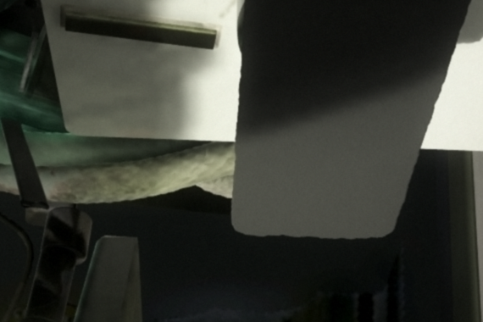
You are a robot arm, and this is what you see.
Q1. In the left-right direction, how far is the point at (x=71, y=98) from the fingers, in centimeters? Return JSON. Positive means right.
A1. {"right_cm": -10.0}

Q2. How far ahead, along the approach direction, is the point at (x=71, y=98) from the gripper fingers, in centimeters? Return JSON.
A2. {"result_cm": 24.8}

